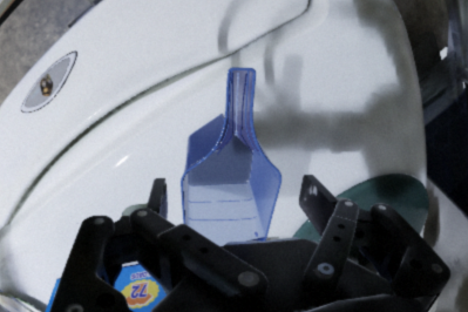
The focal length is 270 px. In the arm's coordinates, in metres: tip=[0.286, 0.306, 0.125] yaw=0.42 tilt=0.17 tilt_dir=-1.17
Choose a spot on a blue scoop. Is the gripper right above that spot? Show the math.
Blue scoop: pixel (230, 208)
Where the gripper would land: (222, 143)
Gap right in the picture: about 0.006 m
Gap up in the picture: about -0.046 m
Picture right, in the arm's axes = (cos(yaw), sin(yaw)) = (cos(0.42), sin(0.42)) = (0.913, 0.408)
Picture up, in the arm's axes = (-sin(yaw), cos(yaw)) = (-0.408, 0.913)
Move = gap right * picture right + gap up * picture up = 0.006 * (0.913, 0.408) + (-0.046) * (-0.408, 0.913) = (0.024, -0.040) m
Target = tip + move = (0.286, 0.306) + (0.024, -0.040) = (0.310, 0.266) m
Distance to move = sqrt(0.024^2 + (-0.040)^2) = 0.047 m
Lined up (within 0.02 m)? 0.047 >= 0.02, so no
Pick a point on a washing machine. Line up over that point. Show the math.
Washing machine: pixel (175, 6)
Where the gripper would land: (222, 143)
Gap right in the picture: about -0.038 m
Gap up in the picture: about 0.112 m
Picture right, in the arm's axes = (cos(yaw), sin(yaw)) = (cos(0.42), sin(0.42)) = (0.913, 0.408)
Picture up, in the arm's axes = (-sin(yaw), cos(yaw)) = (-0.408, 0.913)
Move = gap right * picture right + gap up * picture up = -0.038 * (0.913, 0.408) + 0.112 * (-0.408, 0.913) = (-0.080, 0.087) m
Target = tip + move = (0.286, 0.306) + (-0.080, 0.087) = (0.206, 0.393) m
Distance to move = sqrt((-0.080)^2 + 0.087^2) = 0.118 m
Lined up already (within 0.02 m)? 0.118 >= 0.02, so no
